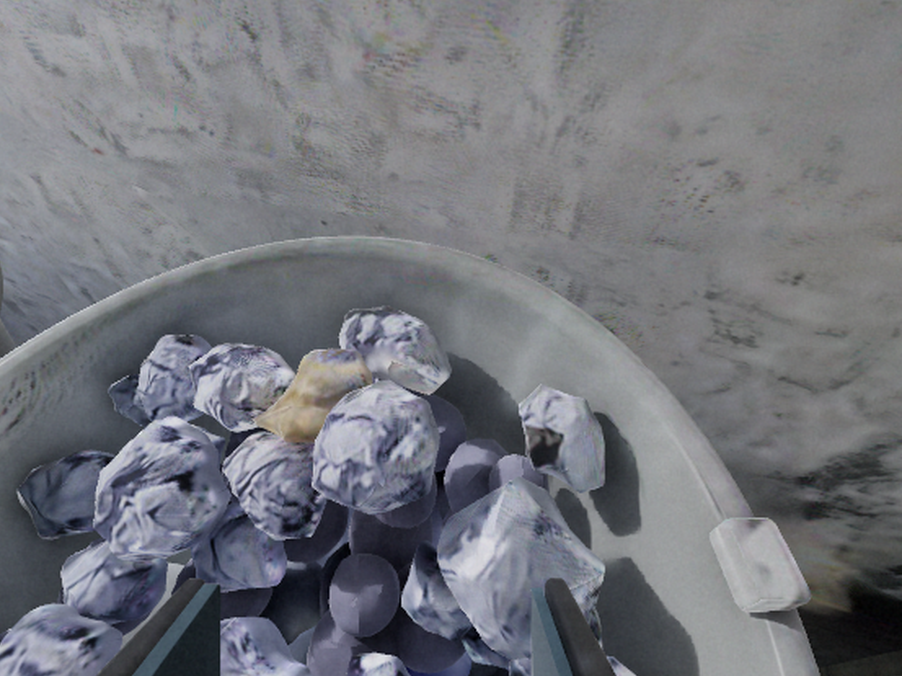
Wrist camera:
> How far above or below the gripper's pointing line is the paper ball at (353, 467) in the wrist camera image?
1.1 cm up
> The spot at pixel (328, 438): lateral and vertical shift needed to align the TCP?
2.3 cm left and 1.7 cm up
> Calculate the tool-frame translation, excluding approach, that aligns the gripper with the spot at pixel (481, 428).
3.8 cm right and 1.6 cm down
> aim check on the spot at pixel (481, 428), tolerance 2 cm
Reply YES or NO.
NO
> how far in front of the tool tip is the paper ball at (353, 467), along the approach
approx. 5.4 cm
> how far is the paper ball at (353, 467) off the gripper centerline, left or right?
1.4 cm left
